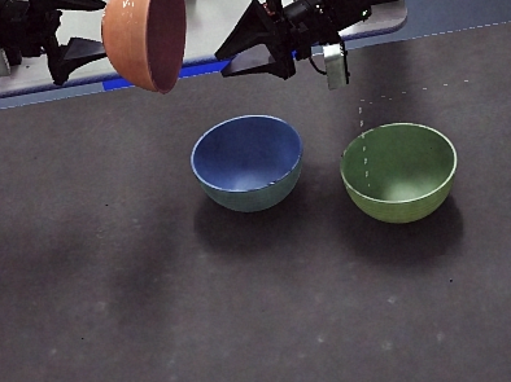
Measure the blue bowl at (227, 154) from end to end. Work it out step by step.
Real span ≈ 14.8 cm
Edges: (202, 186), (300, 137)
Span in the image = √((300 − 202)² + (186 − 137)²) = 110 px
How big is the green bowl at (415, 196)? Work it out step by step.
Real span ≈ 14.5 cm
Edges: (340, 173), (456, 173)
Span in the image = 456 − 340 = 116 px
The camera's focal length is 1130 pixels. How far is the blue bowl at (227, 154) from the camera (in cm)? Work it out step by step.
Distance from the camera = focal length × real span / span in the image = 1130 × 14.8 / 110 = 152.0 cm
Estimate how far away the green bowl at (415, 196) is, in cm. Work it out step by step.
Distance from the camera = focal length × real span / span in the image = 1130 × 14.5 / 116 = 141.2 cm
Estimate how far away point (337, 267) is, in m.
1.414
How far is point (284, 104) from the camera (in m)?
1.639
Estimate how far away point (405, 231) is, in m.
1.441
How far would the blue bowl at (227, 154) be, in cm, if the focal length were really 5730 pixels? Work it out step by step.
Distance from the camera = focal length × real span / span in the image = 5730 × 14.8 / 110 = 770.9 cm
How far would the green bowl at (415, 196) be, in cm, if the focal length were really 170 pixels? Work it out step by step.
Distance from the camera = focal length × real span / span in the image = 170 × 14.5 / 116 = 21.2 cm
